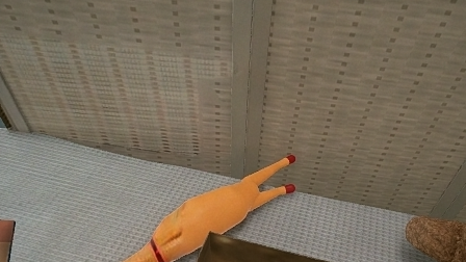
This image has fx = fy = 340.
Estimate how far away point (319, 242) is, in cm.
58.4
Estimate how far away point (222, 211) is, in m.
0.53
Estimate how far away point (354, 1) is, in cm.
49.5
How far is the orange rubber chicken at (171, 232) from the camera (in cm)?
51.0
